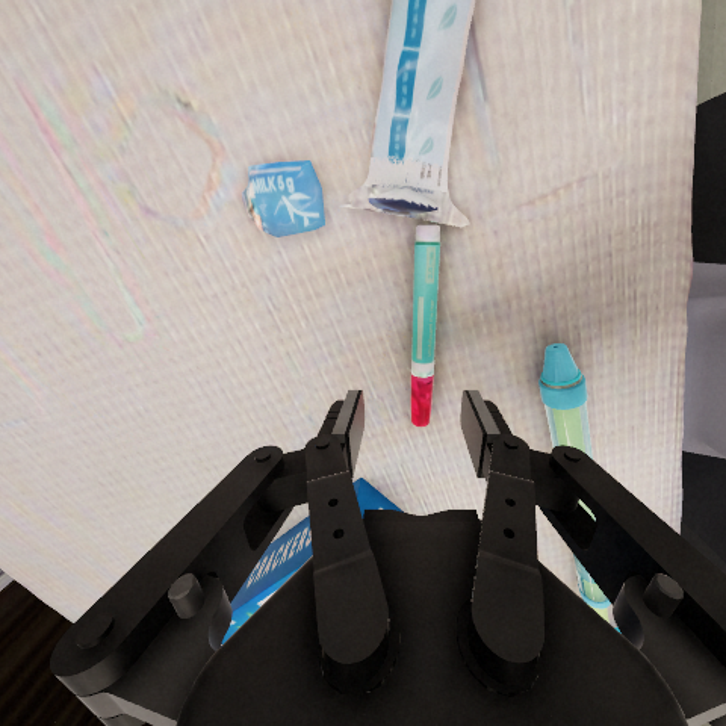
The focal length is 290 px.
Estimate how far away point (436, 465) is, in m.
0.271
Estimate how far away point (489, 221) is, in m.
0.192
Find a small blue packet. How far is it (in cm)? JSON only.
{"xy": [279, 214], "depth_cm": 18.1}
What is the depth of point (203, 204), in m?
0.188
